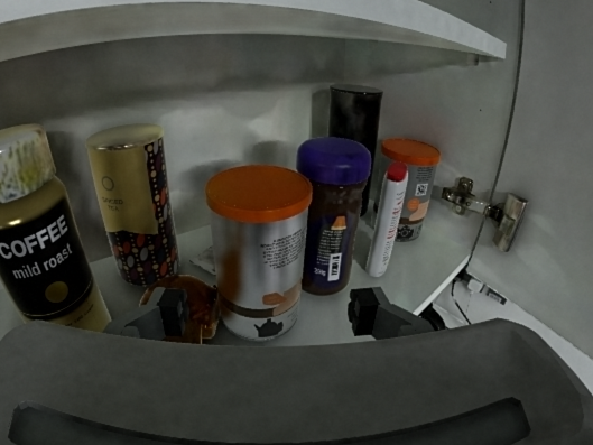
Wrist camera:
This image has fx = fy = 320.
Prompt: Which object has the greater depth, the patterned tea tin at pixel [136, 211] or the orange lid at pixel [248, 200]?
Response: Probably the patterned tea tin.

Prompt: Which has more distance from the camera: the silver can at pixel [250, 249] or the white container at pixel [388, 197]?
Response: Farther: the white container

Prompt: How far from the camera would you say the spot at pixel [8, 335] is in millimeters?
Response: About 78 mm.

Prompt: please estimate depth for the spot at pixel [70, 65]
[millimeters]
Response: Roughly 218 mm.

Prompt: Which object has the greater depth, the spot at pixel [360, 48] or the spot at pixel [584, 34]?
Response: The spot at pixel [360, 48] is deeper.

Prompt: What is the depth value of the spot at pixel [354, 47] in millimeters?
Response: Maybe 417 mm.

